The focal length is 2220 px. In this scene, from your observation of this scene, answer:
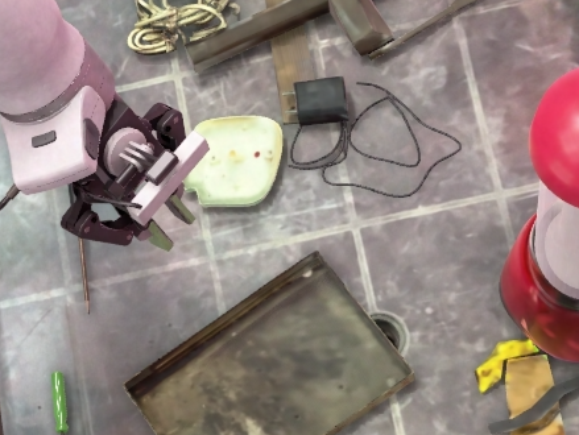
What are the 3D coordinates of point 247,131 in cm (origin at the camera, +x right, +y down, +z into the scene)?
(-4.1, -8.4, 217.1)

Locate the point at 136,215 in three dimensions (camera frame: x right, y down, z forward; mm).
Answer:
(-117, -2, 1700)

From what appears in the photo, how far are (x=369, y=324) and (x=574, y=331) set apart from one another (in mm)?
203

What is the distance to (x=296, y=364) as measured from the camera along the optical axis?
6.782 feet

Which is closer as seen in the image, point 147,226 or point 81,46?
point 81,46

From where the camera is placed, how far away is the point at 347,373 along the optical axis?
205.8 centimetres

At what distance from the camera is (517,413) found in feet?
6.635

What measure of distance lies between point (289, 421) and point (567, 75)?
46.0 cm

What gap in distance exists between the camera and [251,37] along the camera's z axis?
7.163 feet

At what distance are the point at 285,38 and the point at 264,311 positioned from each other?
11.46 inches

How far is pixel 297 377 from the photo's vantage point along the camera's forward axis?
2.062 m

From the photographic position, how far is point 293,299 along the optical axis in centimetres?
209.4

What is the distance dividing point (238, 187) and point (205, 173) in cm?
3.7

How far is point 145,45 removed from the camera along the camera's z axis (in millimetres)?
2199

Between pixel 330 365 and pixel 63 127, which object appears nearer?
pixel 63 127

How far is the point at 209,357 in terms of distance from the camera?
207.9cm
